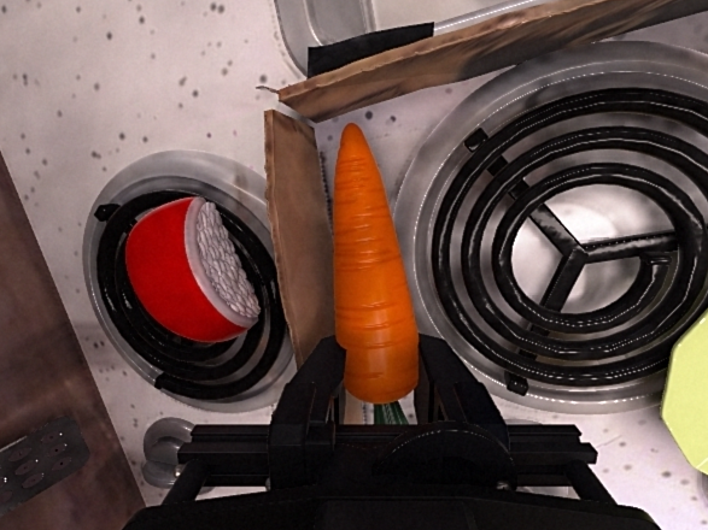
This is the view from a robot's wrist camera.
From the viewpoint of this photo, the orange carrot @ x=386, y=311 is 4.4 inches away.
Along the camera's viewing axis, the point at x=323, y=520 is 2.5 inches out.
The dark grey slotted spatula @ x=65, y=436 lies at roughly 7.1 inches from the camera.
